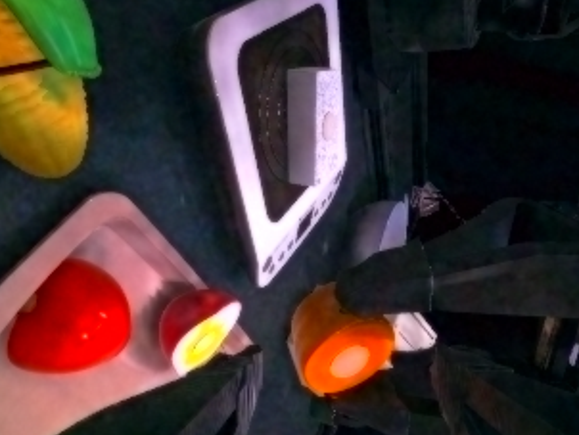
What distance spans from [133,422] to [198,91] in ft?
0.64

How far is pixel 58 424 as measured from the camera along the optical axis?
0.720ft

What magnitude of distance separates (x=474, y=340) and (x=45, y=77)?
2.079 ft

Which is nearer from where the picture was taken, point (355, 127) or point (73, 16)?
point (73, 16)

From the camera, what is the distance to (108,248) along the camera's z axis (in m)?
0.23

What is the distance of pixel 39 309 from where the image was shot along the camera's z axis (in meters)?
0.19

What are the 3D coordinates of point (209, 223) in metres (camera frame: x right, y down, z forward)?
(-0.050, 0.007, 0.306)

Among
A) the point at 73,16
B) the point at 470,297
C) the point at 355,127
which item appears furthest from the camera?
the point at 355,127

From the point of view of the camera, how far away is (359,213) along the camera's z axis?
1.735 ft

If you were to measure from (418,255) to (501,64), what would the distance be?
585mm

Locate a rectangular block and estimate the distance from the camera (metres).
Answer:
(309, 89), 0.287 metres

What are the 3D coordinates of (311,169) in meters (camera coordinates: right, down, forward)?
(0.016, -0.029, 0.303)

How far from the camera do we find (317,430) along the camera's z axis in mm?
574

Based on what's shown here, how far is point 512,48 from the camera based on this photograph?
0.60 meters

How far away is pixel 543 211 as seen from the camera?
14.4 centimetres

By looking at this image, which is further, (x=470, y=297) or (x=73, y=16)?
(x=73, y=16)

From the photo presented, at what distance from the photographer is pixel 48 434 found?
0.21 metres

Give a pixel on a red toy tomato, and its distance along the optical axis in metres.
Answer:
(73,328), 0.190 metres

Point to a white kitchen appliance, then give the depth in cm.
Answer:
[248, 183], 27.4 cm

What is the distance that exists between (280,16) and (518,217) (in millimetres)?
187
